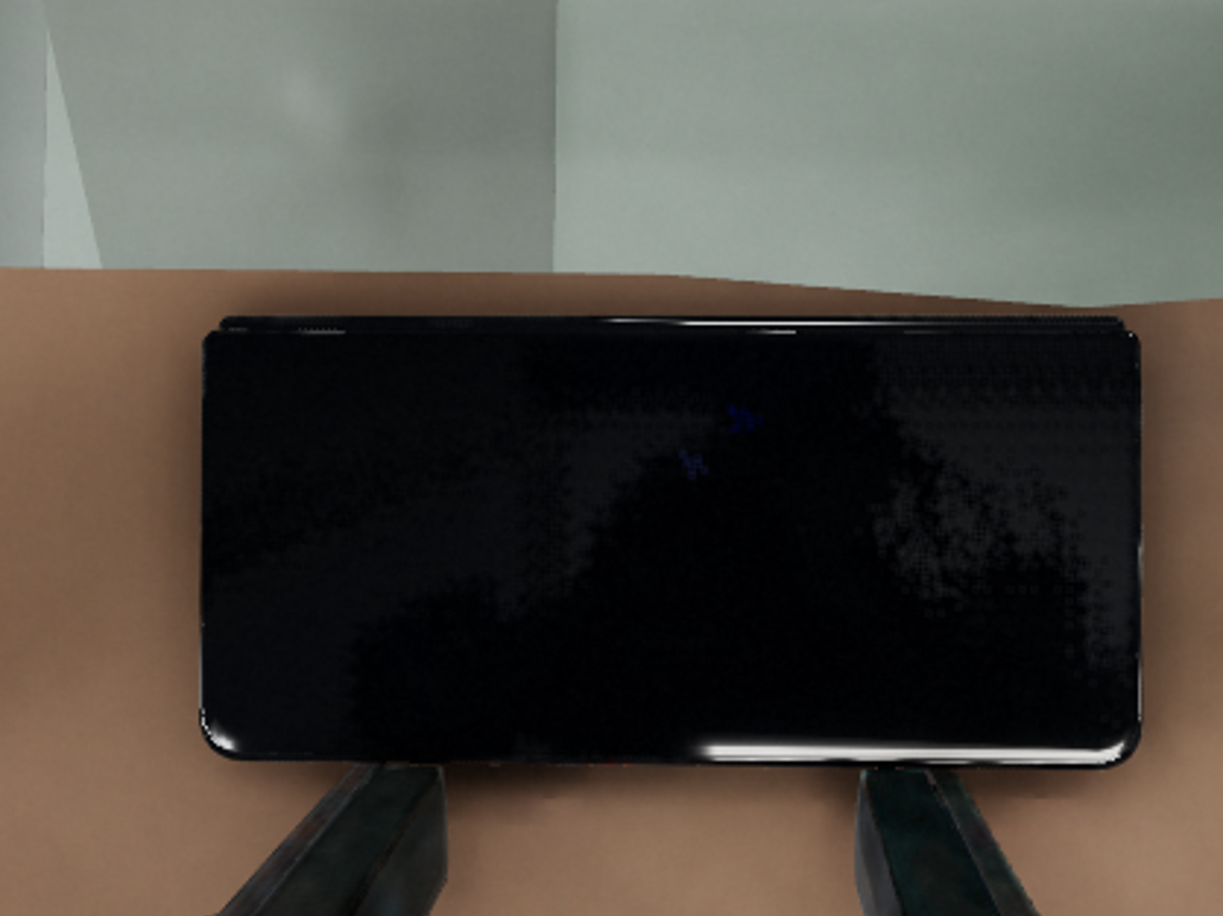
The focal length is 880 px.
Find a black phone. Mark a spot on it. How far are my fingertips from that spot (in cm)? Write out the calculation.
Where the fingertips would meet: at (658, 788), depth ≈ 15.8 cm
Black phone: at (577, 566), depth ≈ 14.5 cm
Forward = object depth − fingertip depth = 14.5 − 15.8 = -1.3 cm
Right of the fingertips ≈ -1.3 cm
Down from the fingertips ≈ -4.3 cm
Distance = √(forward² + right² + down²) = √((-1.3)² + (-1.3)² + (-4.3)²) = 4.7 cm
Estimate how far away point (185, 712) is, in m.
0.158
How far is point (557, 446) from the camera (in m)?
0.145
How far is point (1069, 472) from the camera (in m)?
0.144
